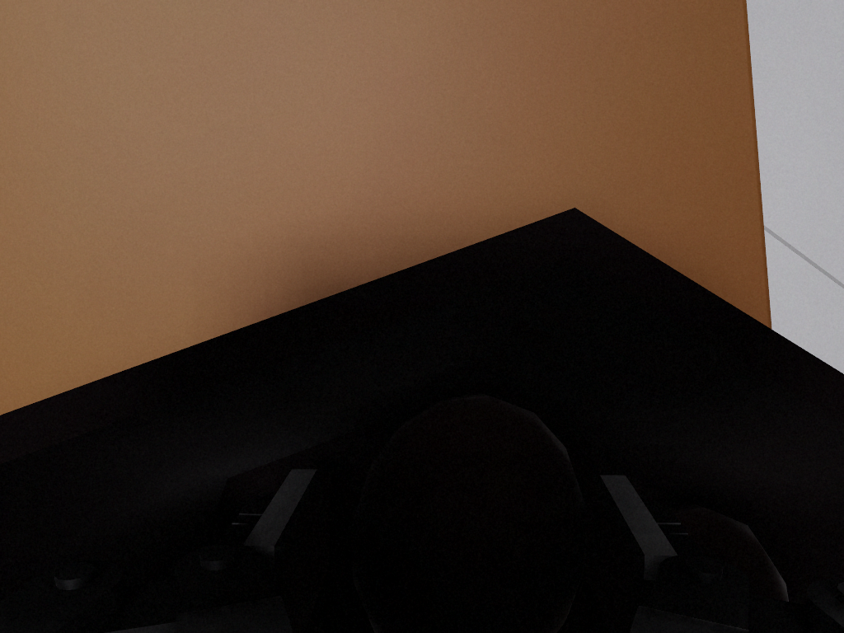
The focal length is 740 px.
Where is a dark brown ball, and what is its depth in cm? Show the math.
Position in the image: (435, 533)
Edge pixels: (355, 513), (587, 513)
Apparent size = 587 - 355 = 232 px
Physical size ≈ 4.4 cm
Depth = focal length × physical size / apparent size = 740 × 4.4 / 232 = 14.0 cm
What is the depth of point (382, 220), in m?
0.164
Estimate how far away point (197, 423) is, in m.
0.111
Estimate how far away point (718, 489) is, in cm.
15.7
